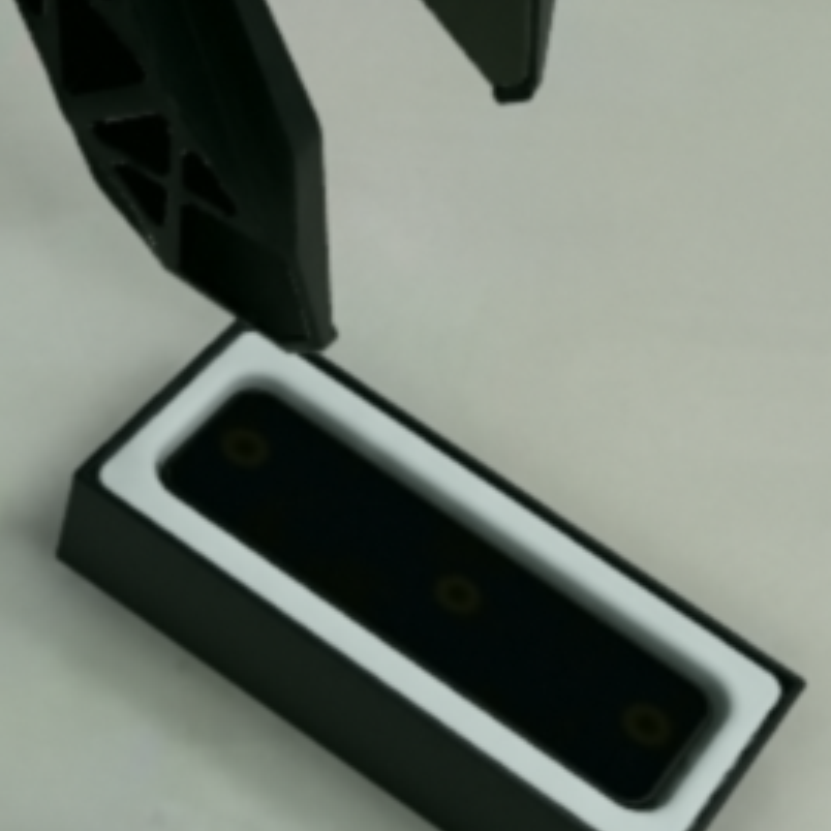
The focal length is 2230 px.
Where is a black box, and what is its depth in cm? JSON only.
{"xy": [330, 662], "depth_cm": 31.7}
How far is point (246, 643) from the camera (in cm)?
32.6
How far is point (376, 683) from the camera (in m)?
0.315
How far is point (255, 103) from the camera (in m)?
0.236
